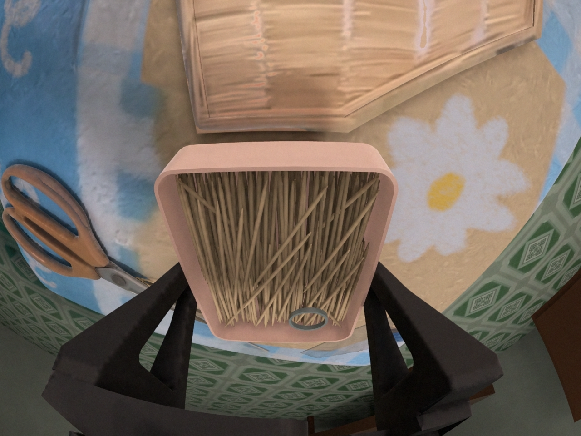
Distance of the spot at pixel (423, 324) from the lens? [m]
0.069 m
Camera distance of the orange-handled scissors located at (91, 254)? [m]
0.168 m
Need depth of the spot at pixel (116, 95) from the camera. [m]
0.113 m
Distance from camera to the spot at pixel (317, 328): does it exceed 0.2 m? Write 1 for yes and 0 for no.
0
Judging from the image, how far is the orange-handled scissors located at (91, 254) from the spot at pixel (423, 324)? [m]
0.217 m
